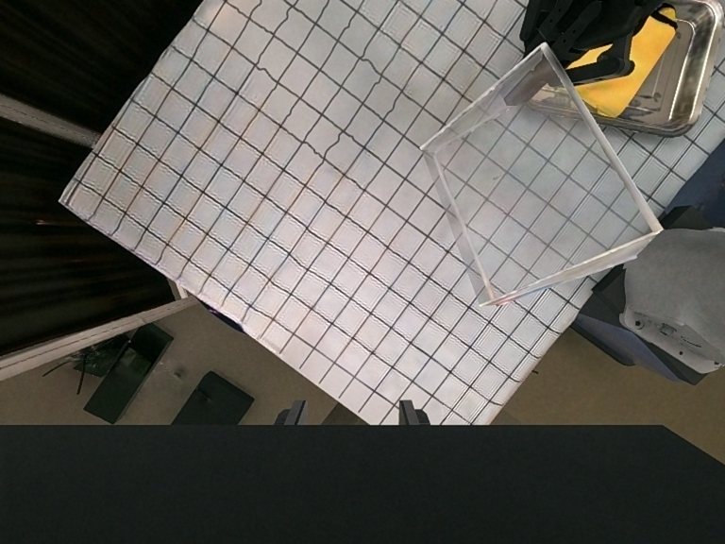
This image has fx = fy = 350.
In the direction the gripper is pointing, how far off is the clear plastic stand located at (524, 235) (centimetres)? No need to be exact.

Estimated 12 cm.

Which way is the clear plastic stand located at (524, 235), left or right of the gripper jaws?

Right.

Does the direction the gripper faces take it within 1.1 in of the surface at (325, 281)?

no

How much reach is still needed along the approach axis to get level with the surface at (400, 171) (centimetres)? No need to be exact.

Roughly 34 cm ahead of the tips.

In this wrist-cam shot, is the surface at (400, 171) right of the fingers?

yes

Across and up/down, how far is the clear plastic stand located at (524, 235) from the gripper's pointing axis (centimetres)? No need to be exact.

The gripper should go 15 cm right and 10 cm up.

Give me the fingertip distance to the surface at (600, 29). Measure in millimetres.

About 349 mm.

